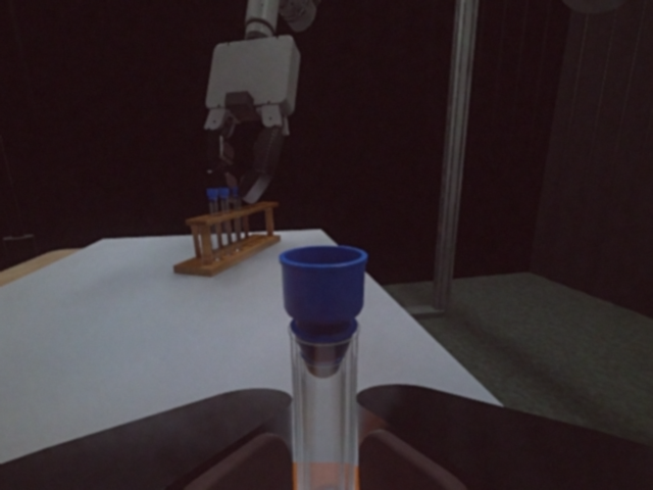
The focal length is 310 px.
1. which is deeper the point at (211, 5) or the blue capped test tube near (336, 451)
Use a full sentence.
Between the point at (211, 5) and the blue capped test tube near (336, 451), the more distant from the lens is the point at (211, 5).
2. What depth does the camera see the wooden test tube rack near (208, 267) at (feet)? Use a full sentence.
Along the camera's viewing axis, the wooden test tube rack near (208, 267) is 1.4 feet out.
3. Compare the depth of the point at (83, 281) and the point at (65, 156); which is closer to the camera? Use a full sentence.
Between the point at (65, 156) and the point at (83, 281), the nearer to the camera turns out to be the point at (83, 281).
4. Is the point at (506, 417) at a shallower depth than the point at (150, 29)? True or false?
True
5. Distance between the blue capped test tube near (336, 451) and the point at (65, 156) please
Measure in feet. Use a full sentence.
The blue capped test tube near (336, 451) and the point at (65, 156) are 6.2 feet apart.
